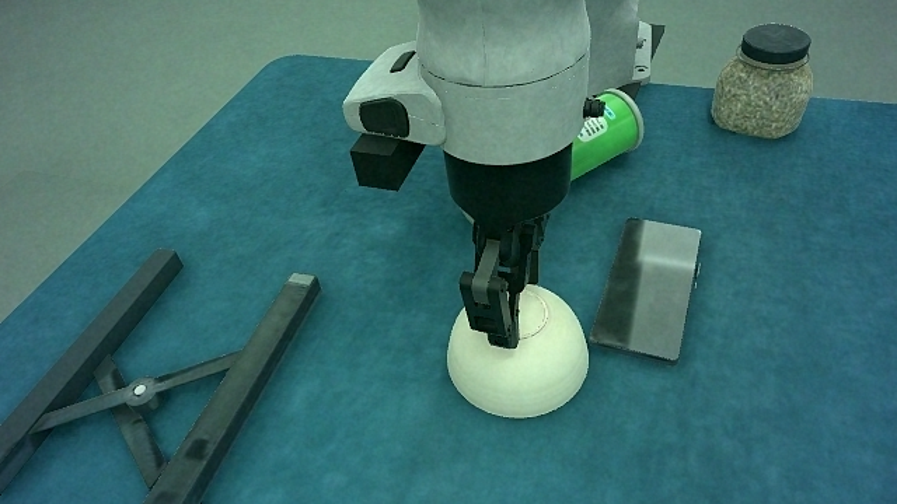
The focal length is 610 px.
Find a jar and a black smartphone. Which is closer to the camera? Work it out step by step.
Jar: at (758, 101), depth ≈ 64.5 cm
Black smartphone: at (660, 291), depth ≈ 52.8 cm
Comparison: 52.8 < 64.5
Closer: black smartphone
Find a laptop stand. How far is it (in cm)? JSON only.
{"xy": [268, 349], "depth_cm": 51.0}
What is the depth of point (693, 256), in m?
0.55
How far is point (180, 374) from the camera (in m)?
0.51
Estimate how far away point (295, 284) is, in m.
0.56
